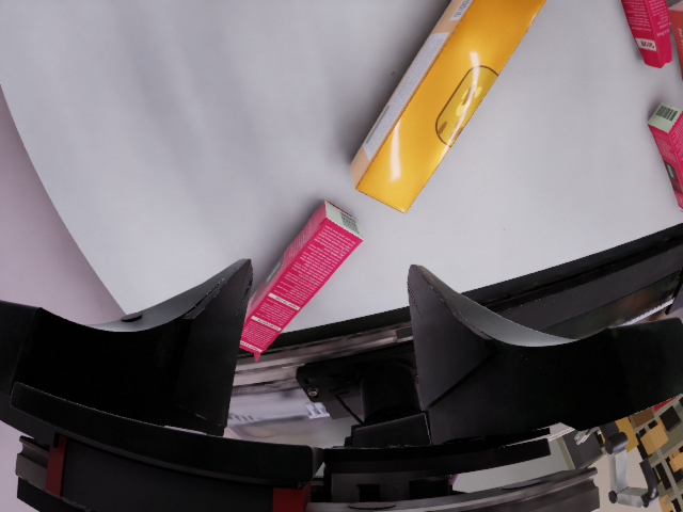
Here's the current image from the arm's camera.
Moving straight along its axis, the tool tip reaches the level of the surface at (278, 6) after 6.0 inches.
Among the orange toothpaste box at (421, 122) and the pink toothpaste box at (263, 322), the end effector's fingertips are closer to the orange toothpaste box.
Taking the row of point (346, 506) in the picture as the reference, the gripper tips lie above it.
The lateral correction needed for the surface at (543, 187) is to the right.
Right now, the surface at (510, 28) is 6.8 inches from the gripper tips.
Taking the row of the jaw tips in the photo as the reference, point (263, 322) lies below it.
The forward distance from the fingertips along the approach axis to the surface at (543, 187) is 4.8 inches.
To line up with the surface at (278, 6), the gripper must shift left.
